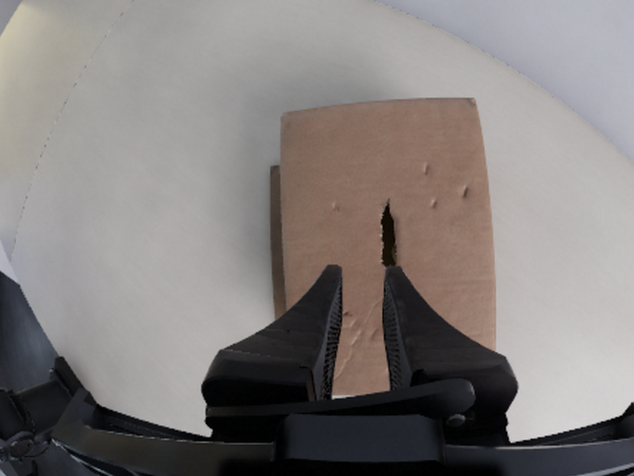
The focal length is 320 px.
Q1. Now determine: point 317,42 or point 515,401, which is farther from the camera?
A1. point 317,42

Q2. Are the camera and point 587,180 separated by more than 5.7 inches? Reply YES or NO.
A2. YES

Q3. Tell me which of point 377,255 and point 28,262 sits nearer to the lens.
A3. point 377,255

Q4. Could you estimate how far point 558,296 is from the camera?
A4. 9.7 inches

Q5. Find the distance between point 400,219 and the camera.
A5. 7.4 inches

